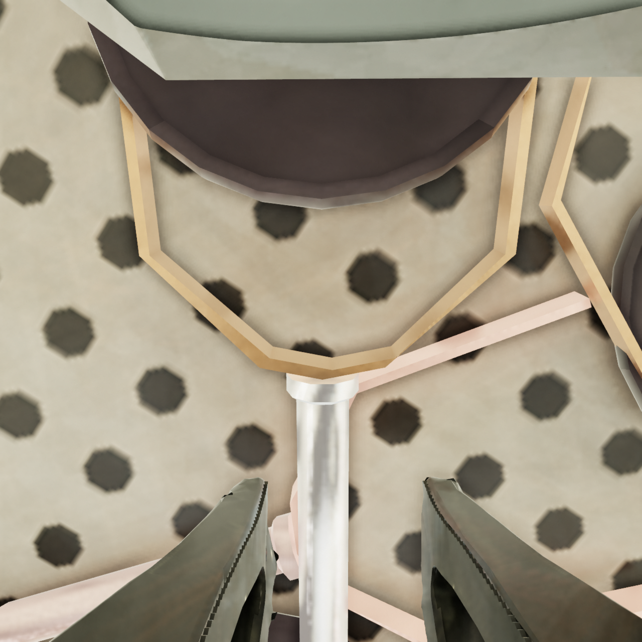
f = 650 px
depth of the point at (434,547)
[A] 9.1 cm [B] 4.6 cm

A

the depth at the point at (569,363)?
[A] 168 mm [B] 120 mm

B

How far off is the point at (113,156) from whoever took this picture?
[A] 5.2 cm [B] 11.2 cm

B

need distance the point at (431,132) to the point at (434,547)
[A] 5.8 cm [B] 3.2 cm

A

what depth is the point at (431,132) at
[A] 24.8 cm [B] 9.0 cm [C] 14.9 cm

B

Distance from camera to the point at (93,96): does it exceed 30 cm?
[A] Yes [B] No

B

